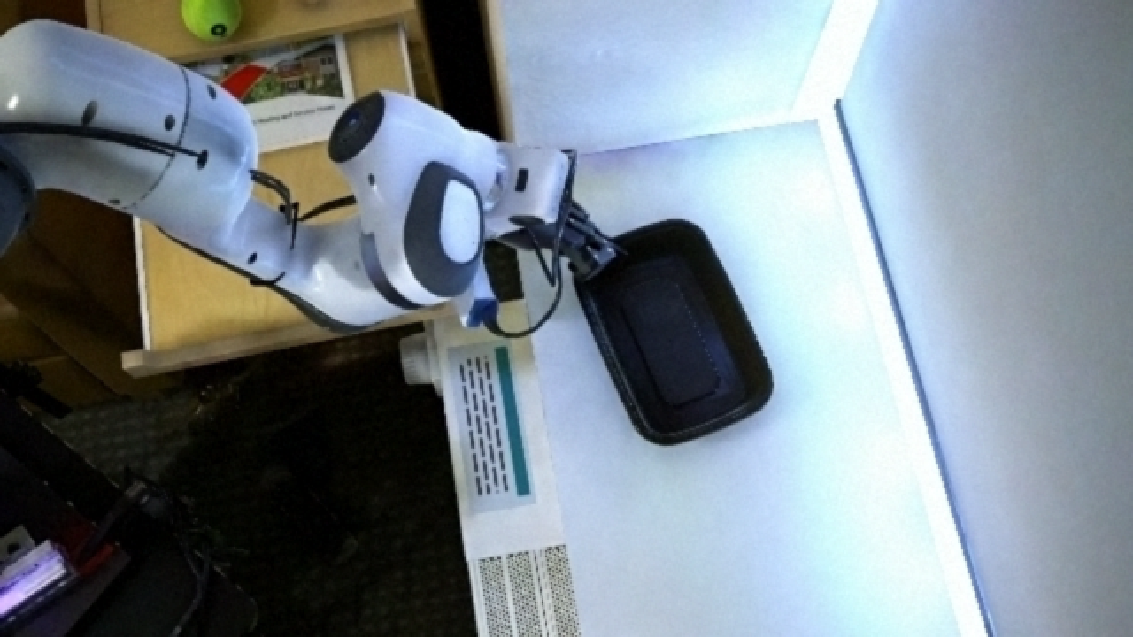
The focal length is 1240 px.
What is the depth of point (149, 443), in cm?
206.6
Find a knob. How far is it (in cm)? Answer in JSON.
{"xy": [416, 358], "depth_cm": 147.2}
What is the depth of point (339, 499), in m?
2.025
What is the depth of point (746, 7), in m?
1.152
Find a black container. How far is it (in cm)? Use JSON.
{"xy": [701, 330], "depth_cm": 127.3}
